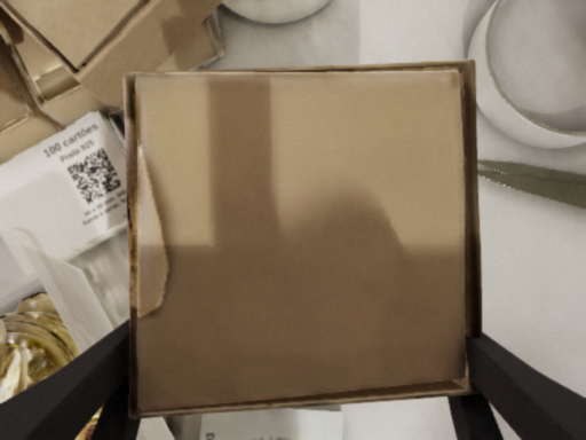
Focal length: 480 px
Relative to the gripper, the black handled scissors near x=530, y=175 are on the right.
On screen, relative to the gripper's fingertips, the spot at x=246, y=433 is lower.
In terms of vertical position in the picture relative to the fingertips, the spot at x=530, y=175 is further up.
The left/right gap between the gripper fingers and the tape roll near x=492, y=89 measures 8.8 cm right.
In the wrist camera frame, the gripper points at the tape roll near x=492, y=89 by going up.
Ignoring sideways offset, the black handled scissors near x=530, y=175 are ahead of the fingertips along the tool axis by 10.9 cm.
